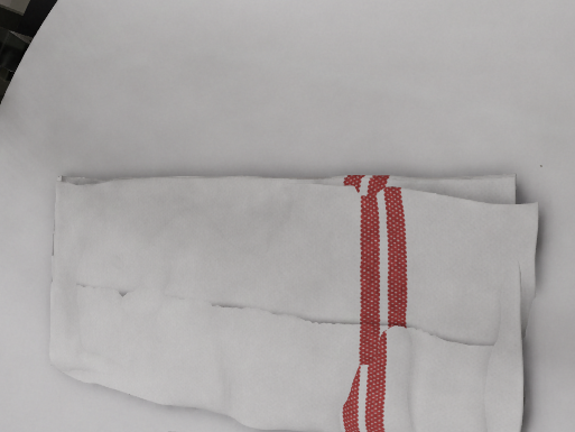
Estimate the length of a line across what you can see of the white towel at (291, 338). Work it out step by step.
Physical size ≈ 14.1 cm
Endpoints: (288, 429), (297, 177)
Apparent size = √((297 − 288)² + (429 − 177)²) = 252 px
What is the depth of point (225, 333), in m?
0.317
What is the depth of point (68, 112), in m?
0.389
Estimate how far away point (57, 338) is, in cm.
36.6
